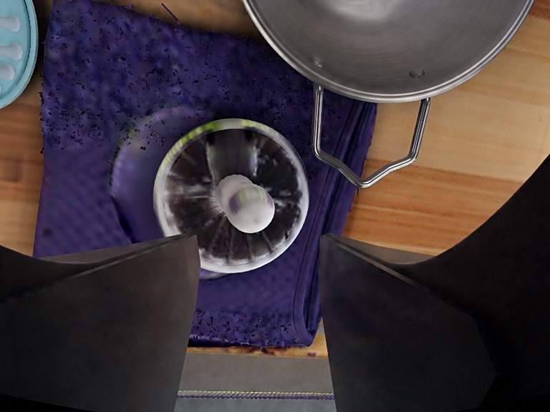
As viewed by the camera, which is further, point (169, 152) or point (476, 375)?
point (169, 152)

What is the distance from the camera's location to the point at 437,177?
0.656ft

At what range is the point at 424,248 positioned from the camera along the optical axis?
20.6 centimetres

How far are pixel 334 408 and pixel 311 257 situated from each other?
0.746 metres

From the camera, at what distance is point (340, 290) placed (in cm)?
9.3

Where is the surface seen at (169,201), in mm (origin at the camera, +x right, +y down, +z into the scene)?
(-31, -1, 153)

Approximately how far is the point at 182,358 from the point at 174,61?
0.296 feet

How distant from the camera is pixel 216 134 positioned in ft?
0.498

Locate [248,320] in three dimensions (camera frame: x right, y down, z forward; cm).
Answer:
(-0.9, 4.0, 18.4)

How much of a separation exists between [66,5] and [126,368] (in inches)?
4.53

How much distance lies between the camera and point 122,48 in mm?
154

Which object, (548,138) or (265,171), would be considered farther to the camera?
(548,138)

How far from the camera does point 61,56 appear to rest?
151mm

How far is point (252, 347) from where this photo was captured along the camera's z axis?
19.8 centimetres

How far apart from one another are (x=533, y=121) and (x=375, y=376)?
6.73 inches

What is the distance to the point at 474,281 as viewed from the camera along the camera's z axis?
3.9cm

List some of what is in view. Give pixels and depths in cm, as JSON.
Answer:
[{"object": "round knobbed disc", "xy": [230, 185], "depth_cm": 14.8}, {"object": "silver metal container", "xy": [313, 35], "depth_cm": 16.5}]

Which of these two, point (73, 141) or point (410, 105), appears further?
point (410, 105)
